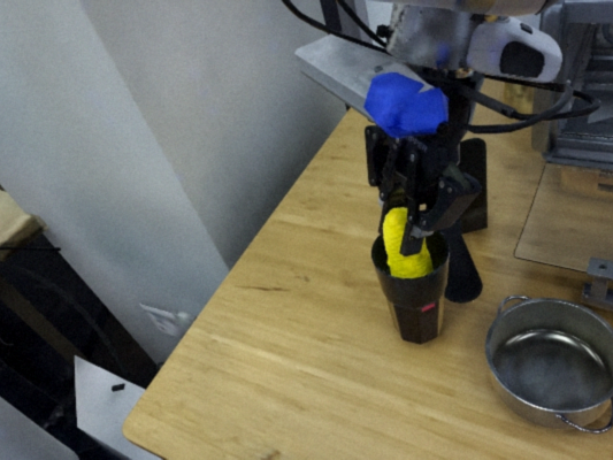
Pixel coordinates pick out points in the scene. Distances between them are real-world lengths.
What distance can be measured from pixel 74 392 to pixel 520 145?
1.562 meters

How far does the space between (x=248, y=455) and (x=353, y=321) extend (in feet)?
0.635

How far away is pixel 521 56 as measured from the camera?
0.379m

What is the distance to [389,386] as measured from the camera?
580mm

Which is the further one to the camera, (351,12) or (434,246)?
(434,246)

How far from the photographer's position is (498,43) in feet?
1.233

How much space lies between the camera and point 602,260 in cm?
55.0

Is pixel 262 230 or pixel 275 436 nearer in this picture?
pixel 275 436

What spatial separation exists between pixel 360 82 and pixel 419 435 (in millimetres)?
361

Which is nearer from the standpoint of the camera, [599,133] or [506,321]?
[506,321]

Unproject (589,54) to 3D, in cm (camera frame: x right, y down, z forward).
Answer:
(40.4, -25.0, 75.6)

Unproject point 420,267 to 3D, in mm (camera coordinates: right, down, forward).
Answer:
(113, 37, 527)

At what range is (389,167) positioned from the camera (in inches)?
19.07

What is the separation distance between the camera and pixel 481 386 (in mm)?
553

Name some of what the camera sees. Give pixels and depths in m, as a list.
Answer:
- pot (572, 358): 0.546 m

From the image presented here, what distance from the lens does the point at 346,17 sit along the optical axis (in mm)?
983

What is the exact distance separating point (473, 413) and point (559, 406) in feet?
0.268

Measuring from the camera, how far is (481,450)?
1.676ft
